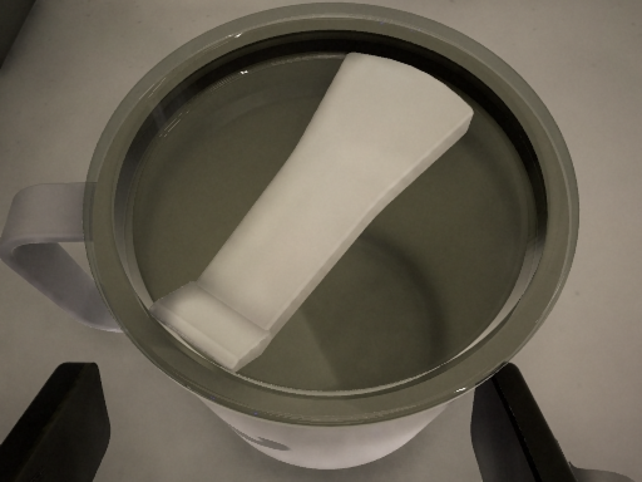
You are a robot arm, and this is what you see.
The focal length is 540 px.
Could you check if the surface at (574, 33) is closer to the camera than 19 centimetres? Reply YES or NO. NO
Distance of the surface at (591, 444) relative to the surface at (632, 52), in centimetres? 18.3 centimetres
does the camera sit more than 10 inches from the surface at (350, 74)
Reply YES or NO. NO
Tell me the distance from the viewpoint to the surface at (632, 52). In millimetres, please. 252 millimetres
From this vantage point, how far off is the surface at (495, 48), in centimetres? 25.5 centimetres
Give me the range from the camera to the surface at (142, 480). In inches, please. 6.8 inches
